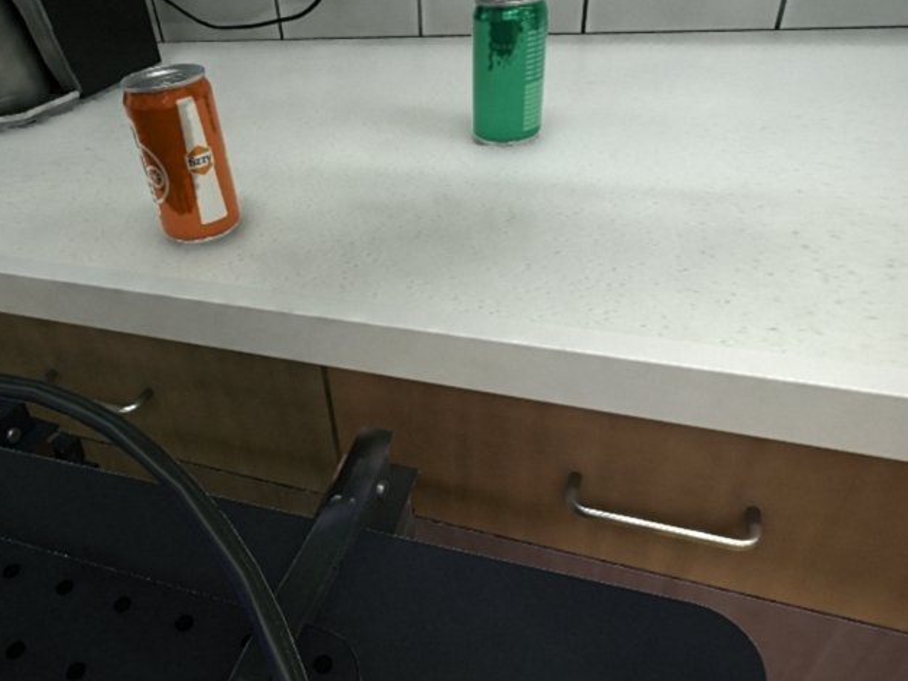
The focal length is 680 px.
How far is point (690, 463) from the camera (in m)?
0.393
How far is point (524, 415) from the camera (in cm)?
41.7
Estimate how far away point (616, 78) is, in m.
0.663
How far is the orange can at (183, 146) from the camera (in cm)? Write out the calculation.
Actual size ~ 11.7 cm
Edges: (158, 66), (212, 239)
Size in the image = sqrt((212 - 158)**2 + (239 - 66)**2) = 181 px
Distance from the camera = focal length * actual size / size in the image = 680 * 11.7 / 181 = 44.0 cm
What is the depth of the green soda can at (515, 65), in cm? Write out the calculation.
Actual size ~ 5.6 cm
Edges: (471, 65), (544, 65)
Size in the image = 544 - 471 = 73 px
Distance from the camera = focal length * actual size / size in the image = 680 * 5.6 / 73 = 52.2 cm
